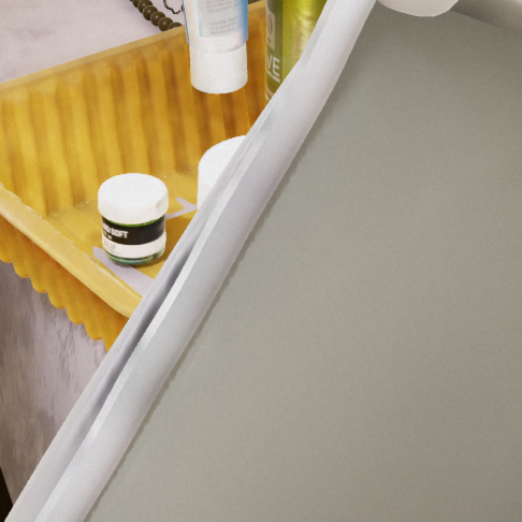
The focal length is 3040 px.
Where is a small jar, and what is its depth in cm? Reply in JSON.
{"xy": [150, 248], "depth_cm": 141.7}
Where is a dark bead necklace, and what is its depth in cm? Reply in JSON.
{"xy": [148, 10], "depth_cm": 163.7}
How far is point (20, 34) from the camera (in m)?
1.630
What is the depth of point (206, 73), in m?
1.433
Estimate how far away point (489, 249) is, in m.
1.119
